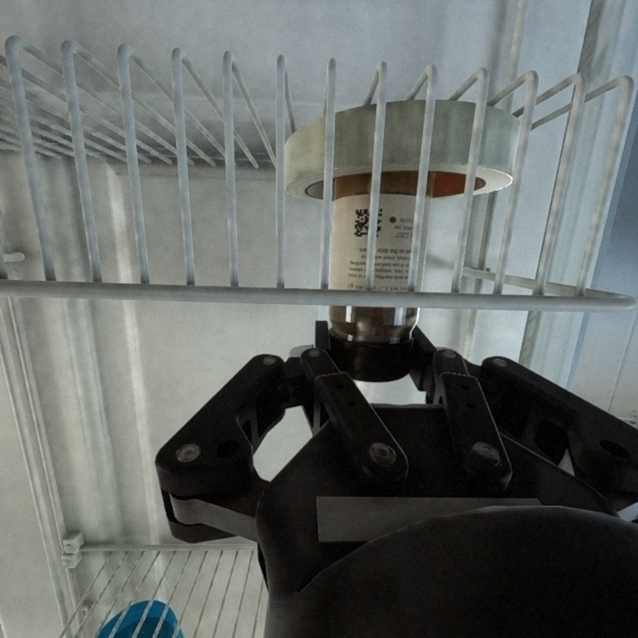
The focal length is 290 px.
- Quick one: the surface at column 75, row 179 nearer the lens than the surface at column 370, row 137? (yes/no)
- No.
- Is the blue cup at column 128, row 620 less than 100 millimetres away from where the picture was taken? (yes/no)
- No.
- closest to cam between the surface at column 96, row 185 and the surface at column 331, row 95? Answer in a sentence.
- Comparing the surface at column 96, row 185 and the surface at column 331, row 95, the smaller distance from the camera belongs to the surface at column 331, row 95.
